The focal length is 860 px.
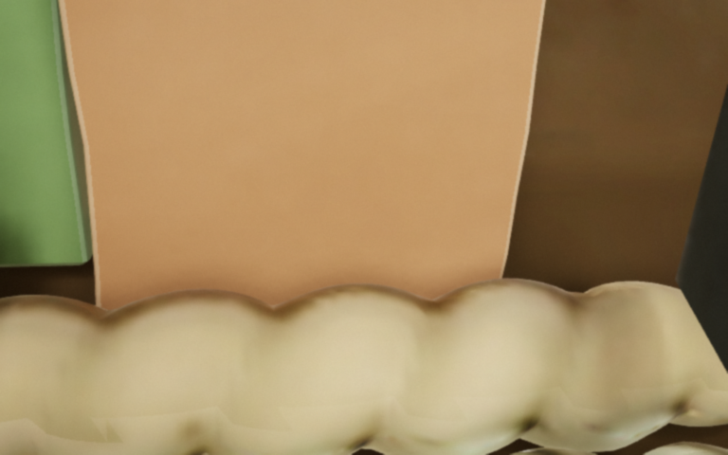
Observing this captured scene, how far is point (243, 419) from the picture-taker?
0.09m

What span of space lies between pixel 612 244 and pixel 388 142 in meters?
0.04

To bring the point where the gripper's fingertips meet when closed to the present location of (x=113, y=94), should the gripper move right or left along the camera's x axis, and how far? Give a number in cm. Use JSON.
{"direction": "left", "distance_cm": 2.3}

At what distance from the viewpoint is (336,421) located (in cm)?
9.1

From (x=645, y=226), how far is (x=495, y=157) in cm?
3.7

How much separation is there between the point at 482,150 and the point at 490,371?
0.03 m

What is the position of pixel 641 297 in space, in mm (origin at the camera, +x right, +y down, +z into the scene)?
(32, 8, 101)

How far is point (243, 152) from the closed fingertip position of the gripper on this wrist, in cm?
2.3

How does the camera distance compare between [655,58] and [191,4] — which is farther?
[655,58]

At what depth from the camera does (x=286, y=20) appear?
0.09 metres

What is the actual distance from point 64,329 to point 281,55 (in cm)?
3.7

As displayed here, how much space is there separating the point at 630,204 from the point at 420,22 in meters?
0.05

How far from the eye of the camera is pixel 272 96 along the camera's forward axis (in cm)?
9.2

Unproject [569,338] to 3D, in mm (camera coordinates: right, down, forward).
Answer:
(23, 13, 97)

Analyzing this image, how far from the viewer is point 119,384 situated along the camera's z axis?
0.286ft

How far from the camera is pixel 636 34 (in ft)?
0.45

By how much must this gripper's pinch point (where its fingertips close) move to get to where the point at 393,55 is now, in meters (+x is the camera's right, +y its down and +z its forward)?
(0.006, -0.013, 0.017)

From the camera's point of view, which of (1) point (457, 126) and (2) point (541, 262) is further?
(2) point (541, 262)

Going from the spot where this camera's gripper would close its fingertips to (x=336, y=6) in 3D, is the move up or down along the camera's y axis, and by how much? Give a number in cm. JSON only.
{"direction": "up", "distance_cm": 1.8}

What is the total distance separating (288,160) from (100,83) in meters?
0.02

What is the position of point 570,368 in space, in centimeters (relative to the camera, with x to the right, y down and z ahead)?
(2.3, 1.6, 9.7)

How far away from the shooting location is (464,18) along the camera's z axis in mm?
91

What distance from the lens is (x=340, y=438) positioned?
3.63 inches

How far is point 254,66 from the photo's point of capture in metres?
0.09
